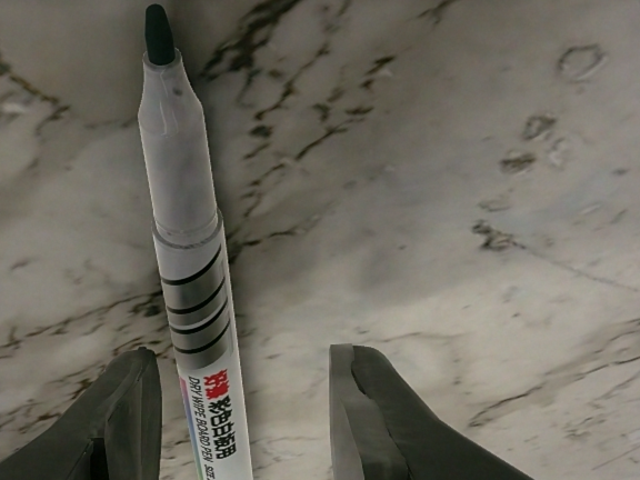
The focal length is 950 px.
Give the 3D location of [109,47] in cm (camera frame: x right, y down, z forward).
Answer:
(-2.6, -2.3, 11.5)

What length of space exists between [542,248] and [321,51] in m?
0.056

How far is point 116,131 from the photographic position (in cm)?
12.6

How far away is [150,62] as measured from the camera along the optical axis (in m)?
0.110

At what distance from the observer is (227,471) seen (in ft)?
0.600

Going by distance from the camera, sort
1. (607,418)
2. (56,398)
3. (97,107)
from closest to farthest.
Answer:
(97,107) → (56,398) → (607,418)

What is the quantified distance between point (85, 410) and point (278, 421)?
79 millimetres

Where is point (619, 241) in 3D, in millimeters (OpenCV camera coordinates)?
(48, 0, 155)

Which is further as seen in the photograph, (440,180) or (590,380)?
(590,380)

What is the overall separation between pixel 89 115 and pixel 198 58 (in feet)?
0.056

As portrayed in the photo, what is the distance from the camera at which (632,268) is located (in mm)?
161

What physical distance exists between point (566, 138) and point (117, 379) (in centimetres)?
7.1

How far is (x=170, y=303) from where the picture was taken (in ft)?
0.467

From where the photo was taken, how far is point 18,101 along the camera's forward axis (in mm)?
121

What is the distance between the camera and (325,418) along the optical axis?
0.633 feet

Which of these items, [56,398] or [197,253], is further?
[56,398]

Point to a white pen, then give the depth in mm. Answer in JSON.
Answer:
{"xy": [177, 159], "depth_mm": 118}

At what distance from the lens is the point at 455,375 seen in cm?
18.4
